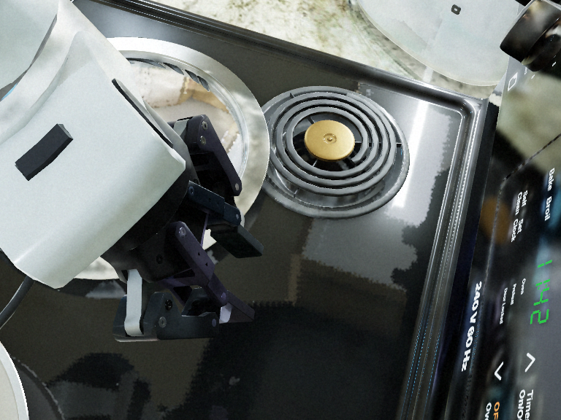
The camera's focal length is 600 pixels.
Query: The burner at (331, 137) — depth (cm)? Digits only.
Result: 66.3
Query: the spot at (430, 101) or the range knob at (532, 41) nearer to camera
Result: range knob at (532, 41)
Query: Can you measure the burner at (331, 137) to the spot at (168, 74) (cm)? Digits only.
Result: 20.2
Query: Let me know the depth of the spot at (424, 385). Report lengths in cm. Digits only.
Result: 52.4
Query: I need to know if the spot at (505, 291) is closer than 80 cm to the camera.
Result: Yes.
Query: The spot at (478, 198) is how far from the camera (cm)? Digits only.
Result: 59.3
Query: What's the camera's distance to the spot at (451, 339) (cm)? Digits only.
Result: 51.2
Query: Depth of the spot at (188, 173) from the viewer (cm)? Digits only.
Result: 29.3
